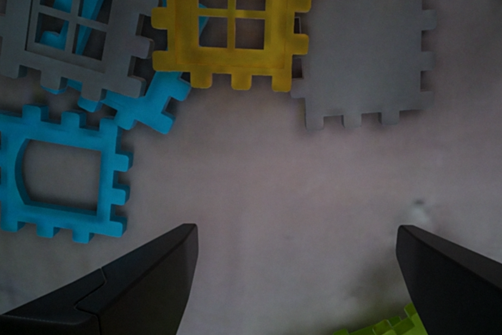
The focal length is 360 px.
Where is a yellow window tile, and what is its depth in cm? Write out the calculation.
Pixel: (278, 41)
Endpoints: (151, 17), (294, 17)
Size in pixels = 294 - 151 = 143 px
Physical size: about 4.8 cm
Distance = focal length * physical size / size in pixels = 360 * 4.8 / 143 = 12.1 cm
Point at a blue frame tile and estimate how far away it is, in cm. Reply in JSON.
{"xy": [15, 133], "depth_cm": 13.6}
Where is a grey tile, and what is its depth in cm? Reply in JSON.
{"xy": [133, 7], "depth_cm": 12.0}
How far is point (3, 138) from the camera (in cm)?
13.6
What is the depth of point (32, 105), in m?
0.133
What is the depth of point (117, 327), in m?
0.061
